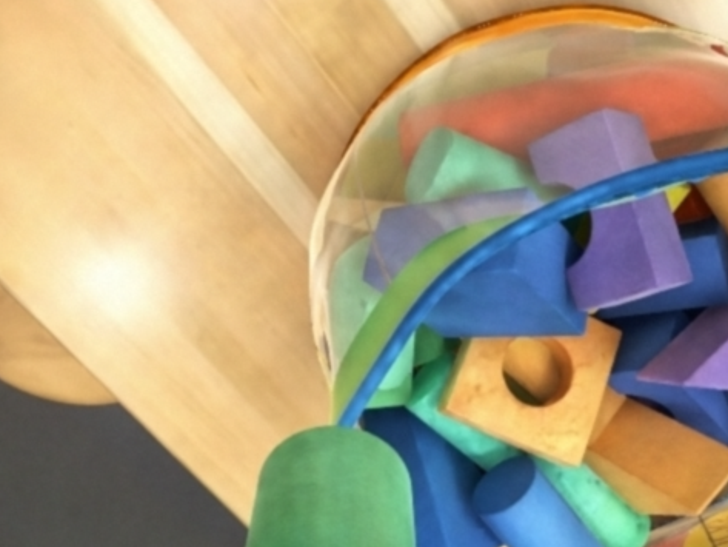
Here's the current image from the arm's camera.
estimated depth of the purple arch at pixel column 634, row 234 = 32.5 centimetres.
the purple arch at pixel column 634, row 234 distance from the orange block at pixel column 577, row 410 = 11.1 centimetres.
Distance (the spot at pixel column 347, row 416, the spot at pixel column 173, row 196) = 31.6 centimetres.
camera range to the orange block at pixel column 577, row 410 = 39.9 centimetres.
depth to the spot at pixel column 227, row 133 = 50.8 centimetres.
